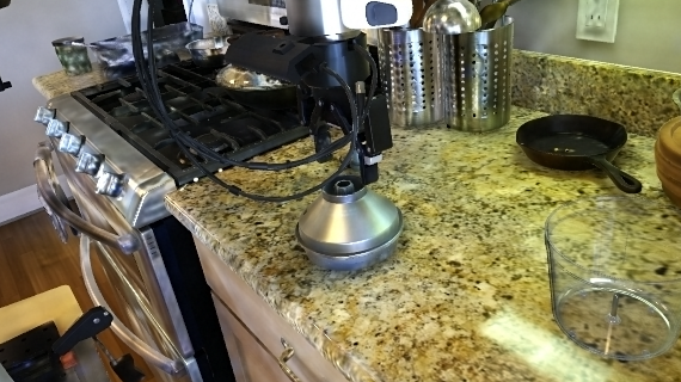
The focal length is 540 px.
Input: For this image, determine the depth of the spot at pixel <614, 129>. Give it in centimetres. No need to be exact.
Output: 84 centimetres.
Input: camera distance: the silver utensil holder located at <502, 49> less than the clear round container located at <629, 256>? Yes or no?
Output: No.
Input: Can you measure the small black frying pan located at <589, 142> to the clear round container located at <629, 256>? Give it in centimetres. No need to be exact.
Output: 36 centimetres.
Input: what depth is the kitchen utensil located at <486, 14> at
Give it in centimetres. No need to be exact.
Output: 84 centimetres.
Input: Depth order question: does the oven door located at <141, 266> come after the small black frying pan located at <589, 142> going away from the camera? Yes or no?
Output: Yes.
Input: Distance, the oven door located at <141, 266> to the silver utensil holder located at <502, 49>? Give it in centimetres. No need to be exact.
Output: 75 centimetres.
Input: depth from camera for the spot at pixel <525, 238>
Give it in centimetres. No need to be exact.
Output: 66 centimetres.
